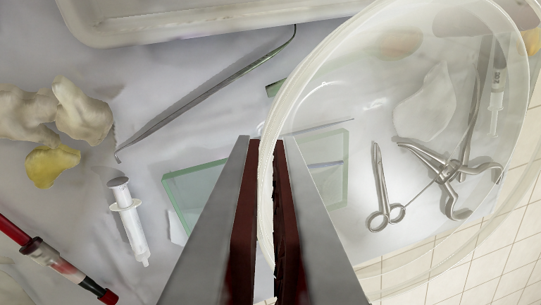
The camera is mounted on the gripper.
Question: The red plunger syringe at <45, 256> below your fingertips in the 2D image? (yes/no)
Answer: yes

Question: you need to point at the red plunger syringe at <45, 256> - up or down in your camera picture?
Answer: down

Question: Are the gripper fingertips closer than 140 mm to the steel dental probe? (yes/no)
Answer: yes

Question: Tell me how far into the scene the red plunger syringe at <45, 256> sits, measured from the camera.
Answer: roughly 173 mm

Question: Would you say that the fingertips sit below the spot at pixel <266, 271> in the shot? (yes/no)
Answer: no

